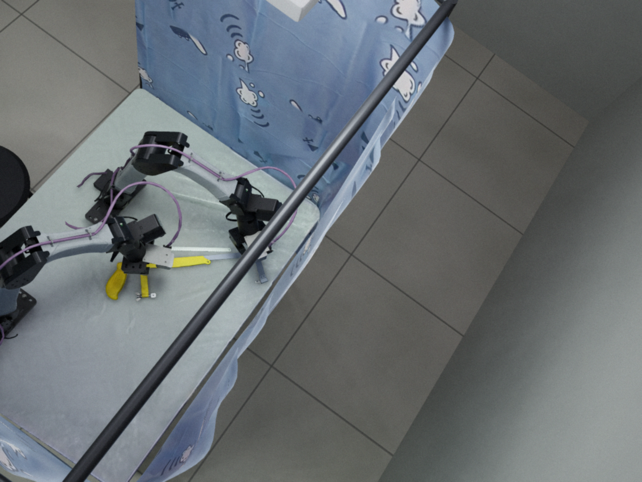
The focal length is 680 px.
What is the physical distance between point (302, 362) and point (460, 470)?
94.4cm

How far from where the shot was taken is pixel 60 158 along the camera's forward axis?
9.298 ft

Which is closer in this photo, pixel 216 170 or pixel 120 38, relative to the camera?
pixel 216 170

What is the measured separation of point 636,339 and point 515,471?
422 millimetres

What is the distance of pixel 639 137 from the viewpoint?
2531mm

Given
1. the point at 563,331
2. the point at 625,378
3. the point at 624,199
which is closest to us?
the point at 625,378

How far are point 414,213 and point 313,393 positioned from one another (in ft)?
3.10

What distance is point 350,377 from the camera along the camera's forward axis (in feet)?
9.13

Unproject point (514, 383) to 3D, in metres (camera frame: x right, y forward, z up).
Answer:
(0.572, 2.022, -0.421)

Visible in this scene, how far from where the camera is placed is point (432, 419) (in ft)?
8.38

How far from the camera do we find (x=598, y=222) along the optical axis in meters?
2.31

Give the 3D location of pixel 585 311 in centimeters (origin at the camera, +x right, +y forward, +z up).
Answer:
(73.3, 189.8, -19.4)

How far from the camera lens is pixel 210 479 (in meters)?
2.53

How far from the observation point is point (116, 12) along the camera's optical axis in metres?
3.13

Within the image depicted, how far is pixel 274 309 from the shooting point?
2811 millimetres

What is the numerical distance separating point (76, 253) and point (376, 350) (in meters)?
1.55

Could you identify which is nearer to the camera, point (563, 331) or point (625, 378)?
point (625, 378)

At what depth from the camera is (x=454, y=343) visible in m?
2.93

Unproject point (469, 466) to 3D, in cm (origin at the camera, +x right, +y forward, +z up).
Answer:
(41.7, 191.8, -63.0)

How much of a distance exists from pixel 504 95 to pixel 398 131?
2.076ft

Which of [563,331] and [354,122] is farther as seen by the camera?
[563,331]

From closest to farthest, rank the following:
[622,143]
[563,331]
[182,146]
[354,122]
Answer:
[354,122] → [182,146] → [563,331] → [622,143]

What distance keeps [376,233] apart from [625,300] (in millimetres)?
1430
